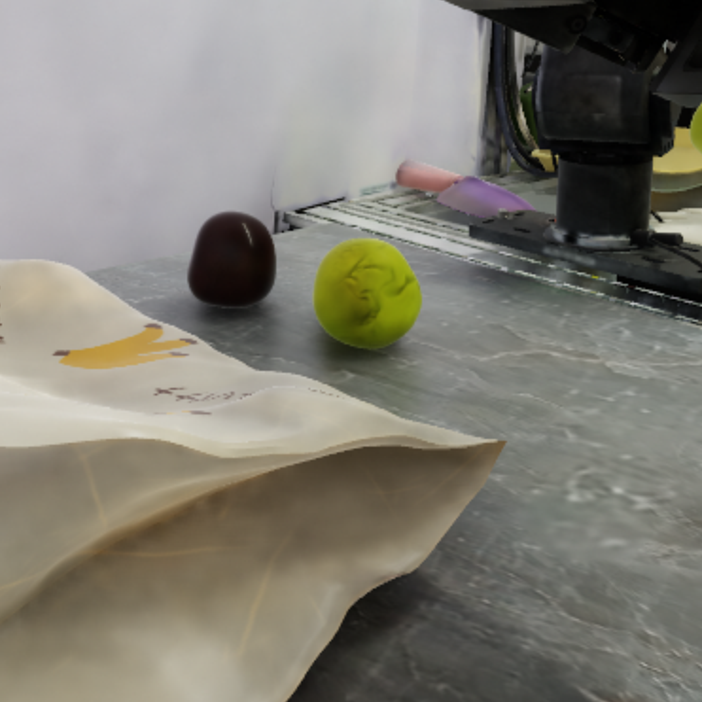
Please give distance of the dark purple mangosteen @ x=237, y=280 from the spot at x=464, y=366. Round it. -> 6 in.
Please give distance of the purple scoop @ x=453, y=186 from the spot at x=137, y=460. Round it. -> 27 in.
Please give distance of the spot at x=23, y=487 from the spot at x=468, y=277. Round it. -> 19 in.
Please give distance of the spot at x=299, y=369 from the spot at x=405, y=305. Round it. -> 3 in.
depth of the purple scoop @ x=453, y=186
Round it. -> 35 in.
Give me the range from the camera to the dark purple mangosteen @ x=237, y=280. Round it. -> 23 in.
From the camera's point of view, is the spot at x=405, y=305 or the spot at x=137, y=460 farther away? -> The spot at x=405, y=305.
What's the depth of the spot at x=299, y=369 in this frame? Round it. -> 21 in.
